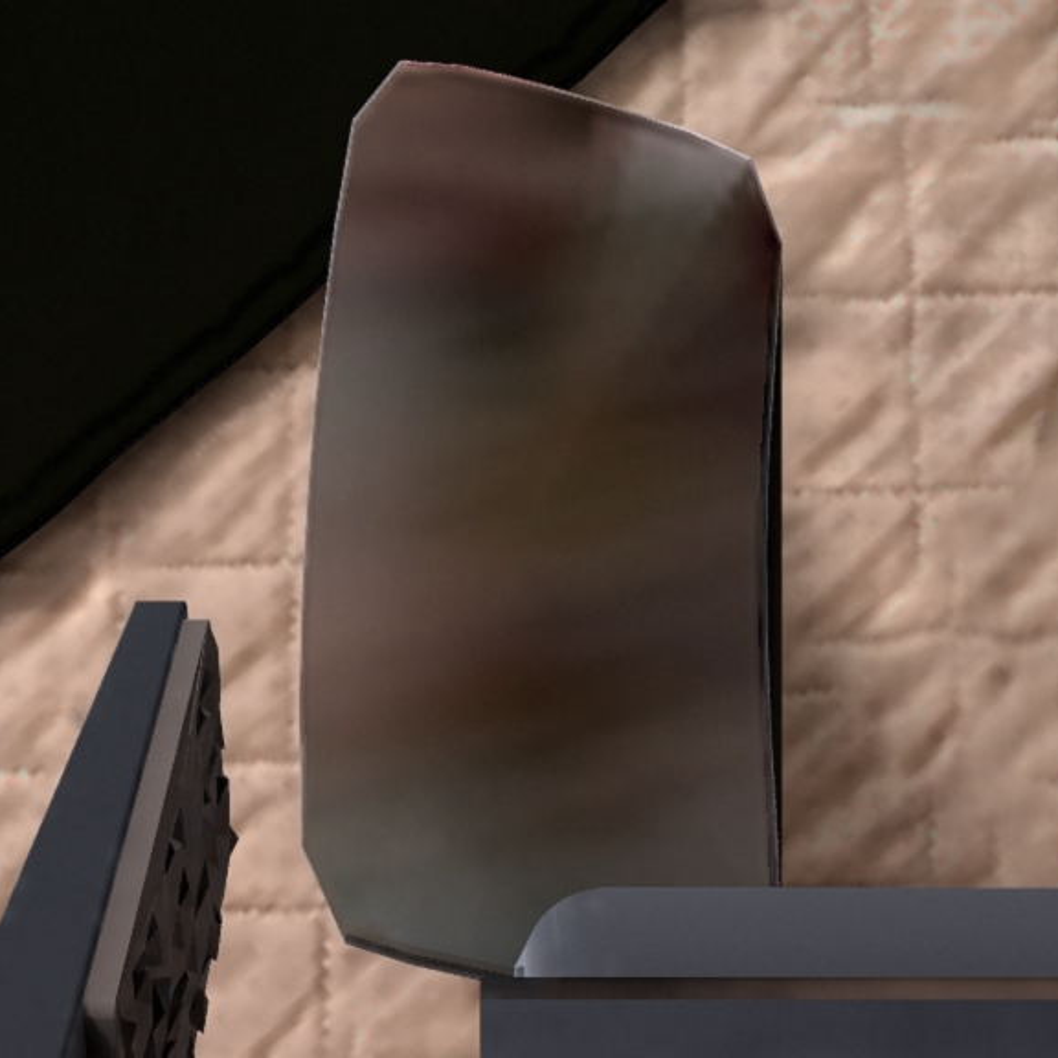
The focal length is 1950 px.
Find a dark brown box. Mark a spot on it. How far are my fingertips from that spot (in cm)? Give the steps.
Where the fingertips would meet: pixel (654, 740), depth ≈ 16.2 cm
Dark brown box: pixel (627, 502), depth ≈ 18.8 cm
Forward = object depth − fingertip depth = 18.8 − 16.2 = 2.6 cm
Right of the fingertips ≈ -0.1 cm
Down from the fingertips ≈ -2.0 cm
Distance = √(forward² + right² + down²) = √(2.6² + (-0.1)² + (-2.0)²) = 3.3 cm
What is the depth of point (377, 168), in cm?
19.5
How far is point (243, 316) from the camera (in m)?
0.301
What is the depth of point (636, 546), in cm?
18.7
